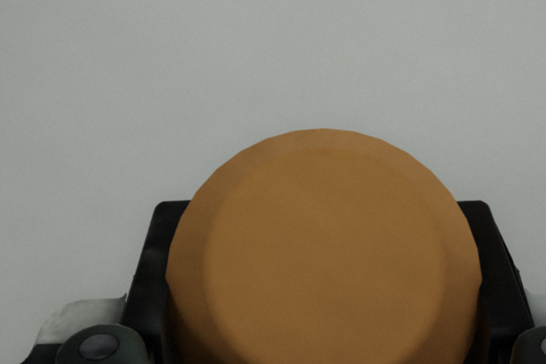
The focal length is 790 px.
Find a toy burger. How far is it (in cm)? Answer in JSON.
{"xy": [309, 289], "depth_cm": 10.9}
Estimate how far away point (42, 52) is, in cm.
23.5
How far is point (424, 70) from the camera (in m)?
0.230
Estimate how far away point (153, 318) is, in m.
0.115
